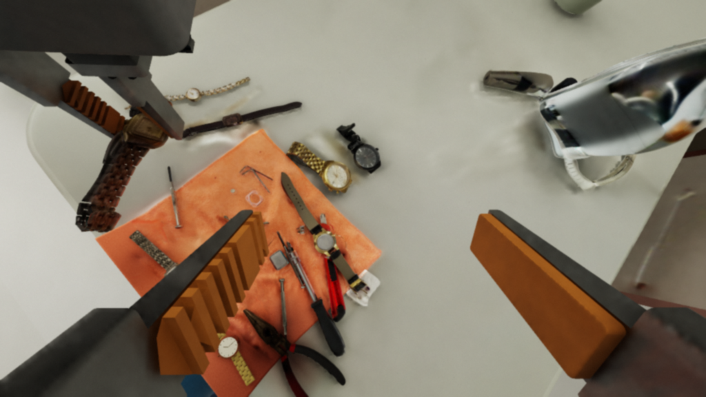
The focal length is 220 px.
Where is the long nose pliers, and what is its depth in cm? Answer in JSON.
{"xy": [259, 322], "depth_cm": 29.2}
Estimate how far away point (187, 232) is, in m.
0.31
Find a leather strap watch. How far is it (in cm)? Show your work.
Pixel: (328, 243)
Endpoints: (282, 188), (363, 287)
Span in pixels = √((363 - 282)² + (287 - 188)²) = 128 px
Actual span ≈ 19.7 cm
Distance from the camera = focal length × actual span / span in pixels = 220 × 19.7 / 128 = 33.9 cm
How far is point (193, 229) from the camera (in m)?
0.32
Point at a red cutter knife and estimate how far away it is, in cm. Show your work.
Pixel: (332, 278)
Endpoints: (331, 260), (339, 320)
Span in pixels = √((339 - 331)² + (320 - 260)²) = 61 px
Actual span ≈ 8.2 cm
Distance from the camera = focal length × actual span / span in pixels = 220 × 8.2 / 61 = 29.6 cm
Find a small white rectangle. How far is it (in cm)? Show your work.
Pixel: (371, 283)
Endpoints: (355, 301), (374, 275)
Span in pixels = √((374 - 355)² + (301 - 275)²) = 32 px
Actual span ≈ 4.6 cm
Distance from the camera = focal length × actual span / span in pixels = 220 × 4.6 / 32 = 31.6 cm
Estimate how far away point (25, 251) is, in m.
0.91
